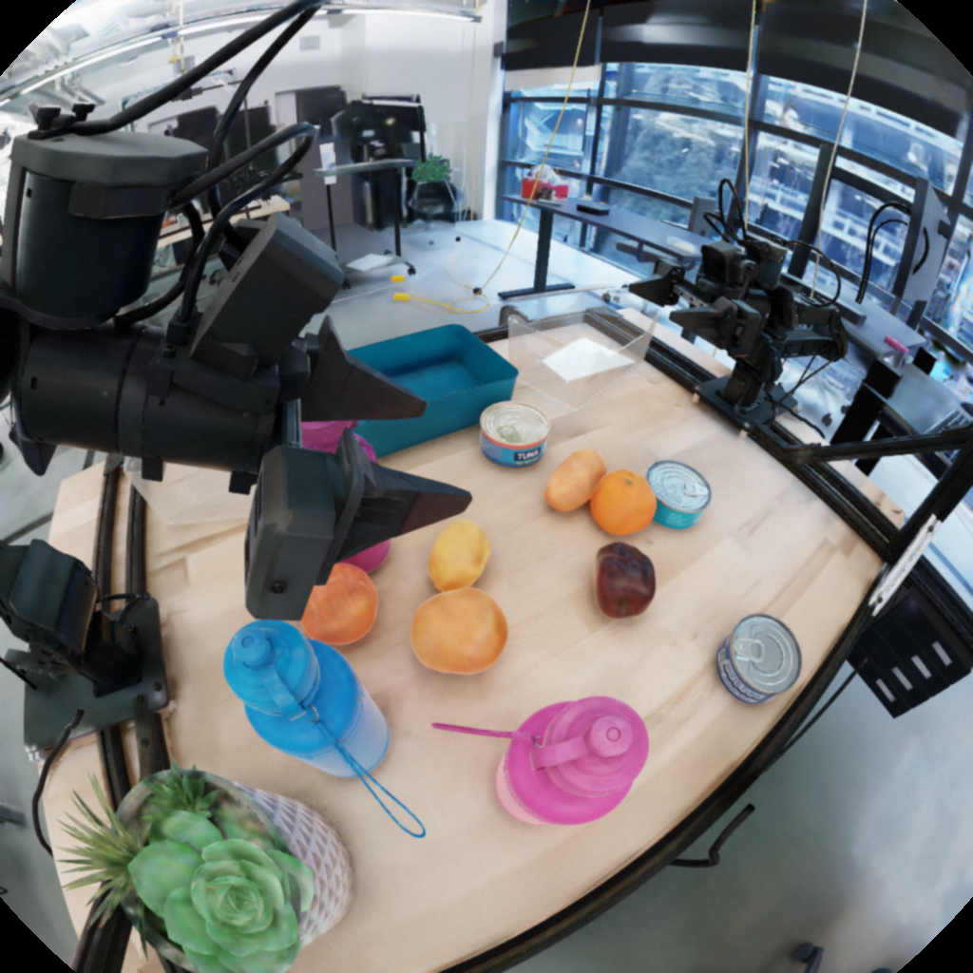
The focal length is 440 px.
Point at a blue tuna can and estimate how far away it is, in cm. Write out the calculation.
Pixel: (512, 438)
Edges: (480, 435), (548, 435)
Span in the image = 548 - 480 = 68 px
True span ~ 8.3 cm
Distance = focal length * true span / span in the image = 440 * 8.3 / 68 = 53.7 cm
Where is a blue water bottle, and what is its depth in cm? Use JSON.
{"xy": [329, 721], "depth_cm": 20.1}
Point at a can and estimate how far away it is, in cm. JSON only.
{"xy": [751, 670], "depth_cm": 32.4}
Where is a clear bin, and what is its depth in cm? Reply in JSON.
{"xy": [586, 358], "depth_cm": 55.1}
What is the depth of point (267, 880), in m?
0.13
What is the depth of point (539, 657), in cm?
37.1
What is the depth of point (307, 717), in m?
0.20
